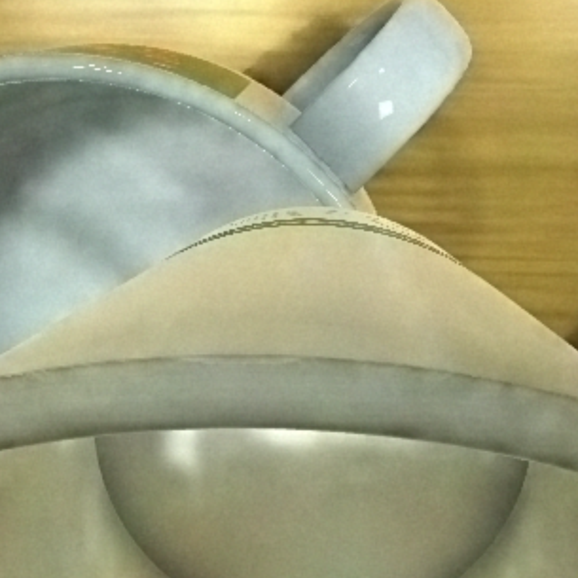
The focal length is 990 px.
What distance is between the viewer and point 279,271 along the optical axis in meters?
0.069

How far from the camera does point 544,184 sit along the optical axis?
24.7cm

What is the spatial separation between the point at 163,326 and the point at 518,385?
0.023 m

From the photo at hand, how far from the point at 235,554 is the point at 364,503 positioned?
0.067ft

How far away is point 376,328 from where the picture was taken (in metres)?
0.049

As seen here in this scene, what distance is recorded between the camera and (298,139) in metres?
0.167

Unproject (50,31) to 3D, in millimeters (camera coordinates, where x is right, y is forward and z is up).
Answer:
(-58, 242, 63)

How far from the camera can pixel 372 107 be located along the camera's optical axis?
16.7 centimetres

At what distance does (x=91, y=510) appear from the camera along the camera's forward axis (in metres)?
0.137

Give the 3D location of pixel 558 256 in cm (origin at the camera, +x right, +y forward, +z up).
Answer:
(6.9, 25.2, 0.8)

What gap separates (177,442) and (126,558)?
1.8 cm

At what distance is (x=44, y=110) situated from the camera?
22.7cm

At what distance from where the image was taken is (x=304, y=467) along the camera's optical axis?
141mm

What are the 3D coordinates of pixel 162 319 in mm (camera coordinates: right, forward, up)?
(-7, 53, -2)

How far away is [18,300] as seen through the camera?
0.824 ft
